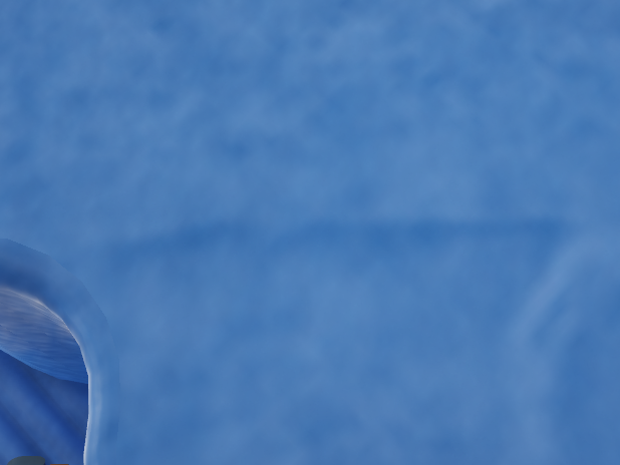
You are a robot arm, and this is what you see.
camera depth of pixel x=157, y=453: 7.6 cm
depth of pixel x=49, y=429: 12.9 cm
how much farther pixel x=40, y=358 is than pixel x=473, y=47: 2.8 cm
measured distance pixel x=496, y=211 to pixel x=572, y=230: 0.8 cm
